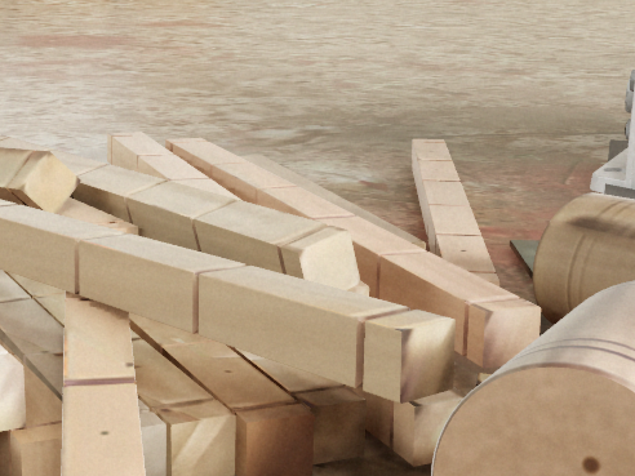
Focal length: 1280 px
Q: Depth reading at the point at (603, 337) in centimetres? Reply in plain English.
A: Seen from the camera, the point at (603, 337) lies at a depth of 29.6 centimeters.
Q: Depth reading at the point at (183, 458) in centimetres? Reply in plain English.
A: Seen from the camera, the point at (183, 458) lies at a depth of 39.3 centimeters.
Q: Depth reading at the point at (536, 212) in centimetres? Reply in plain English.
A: Seen from the camera, the point at (536, 212) lies at a depth of 77.3 centimeters.
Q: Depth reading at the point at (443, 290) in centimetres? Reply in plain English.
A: Seen from the camera, the point at (443, 290) lies at a depth of 46.8 centimeters.
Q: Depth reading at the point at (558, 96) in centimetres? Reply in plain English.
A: Seen from the camera, the point at (558, 96) lies at a depth of 125.4 centimeters.
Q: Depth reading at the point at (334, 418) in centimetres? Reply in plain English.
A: Seen from the camera, the point at (334, 418) lies at a depth of 41.5 centimeters.
